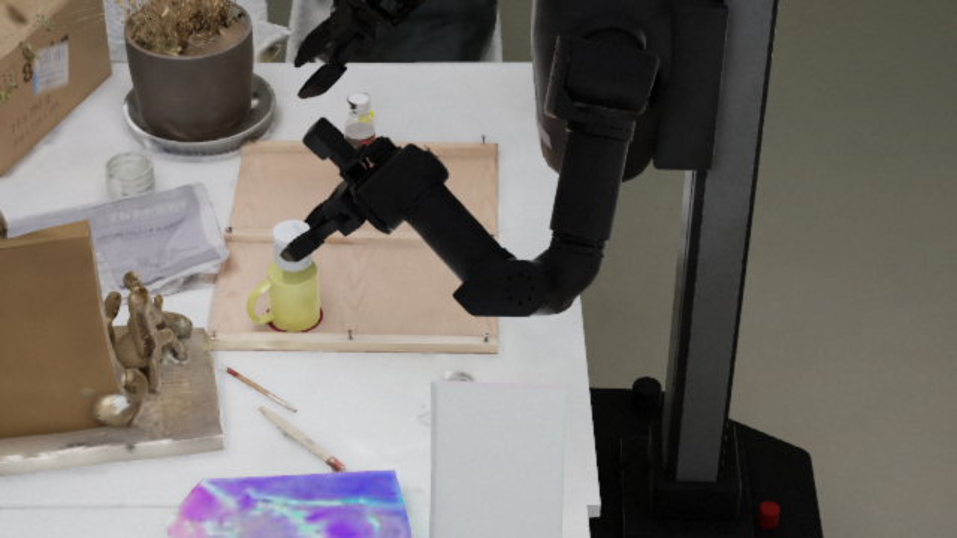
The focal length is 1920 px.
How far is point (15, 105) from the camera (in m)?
3.368
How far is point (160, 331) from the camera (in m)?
2.888
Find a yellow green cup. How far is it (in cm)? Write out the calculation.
Pixel: (299, 298)
Endpoints: (249, 294), (318, 297)
Size in pixels = sqrt((318 - 249)**2 + (297 - 294)**2) = 69 px
True size ~ 10.7 cm
Distance from the camera = focal length * true size / size in pixels = 1920 * 10.7 / 69 = 297.7 cm
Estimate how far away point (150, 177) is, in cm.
331.6
